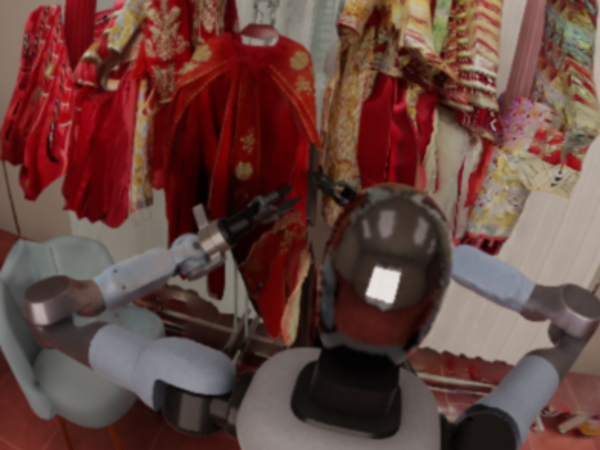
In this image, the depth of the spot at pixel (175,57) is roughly 44.3 inches.
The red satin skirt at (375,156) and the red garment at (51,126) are 46.0 inches apart.
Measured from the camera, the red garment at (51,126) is 48.7 inches away.
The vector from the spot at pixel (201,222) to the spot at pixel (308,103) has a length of 18.7 inches.
